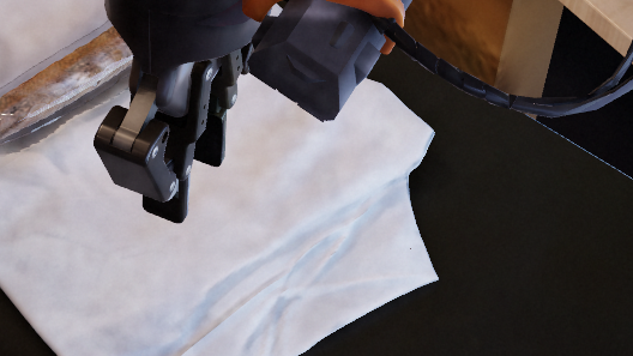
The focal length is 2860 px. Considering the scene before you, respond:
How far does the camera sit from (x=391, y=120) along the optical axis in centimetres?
164.0

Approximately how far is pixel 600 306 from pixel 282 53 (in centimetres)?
47.7

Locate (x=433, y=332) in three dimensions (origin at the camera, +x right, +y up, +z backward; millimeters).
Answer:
(65, -86, -1588)

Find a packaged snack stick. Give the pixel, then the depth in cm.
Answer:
(97, 49), 164.1 cm

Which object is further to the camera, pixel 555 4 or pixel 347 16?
pixel 555 4

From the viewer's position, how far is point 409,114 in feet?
5.383

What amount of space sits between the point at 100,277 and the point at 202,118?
0.956ft

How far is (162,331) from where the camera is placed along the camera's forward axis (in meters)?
1.556

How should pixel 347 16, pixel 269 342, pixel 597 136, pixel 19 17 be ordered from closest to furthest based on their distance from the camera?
pixel 347 16, pixel 269 342, pixel 19 17, pixel 597 136

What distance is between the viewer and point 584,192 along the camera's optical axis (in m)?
1.656

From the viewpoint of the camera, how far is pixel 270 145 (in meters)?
1.624

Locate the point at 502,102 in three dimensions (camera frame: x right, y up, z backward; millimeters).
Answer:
(78, 32, -1197)

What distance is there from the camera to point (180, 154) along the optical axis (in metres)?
1.311

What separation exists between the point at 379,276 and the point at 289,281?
0.051 metres

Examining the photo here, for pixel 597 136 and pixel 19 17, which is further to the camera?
pixel 597 136

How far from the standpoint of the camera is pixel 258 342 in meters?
1.567

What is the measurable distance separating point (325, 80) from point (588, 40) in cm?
142.2

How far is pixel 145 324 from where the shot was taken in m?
1.555
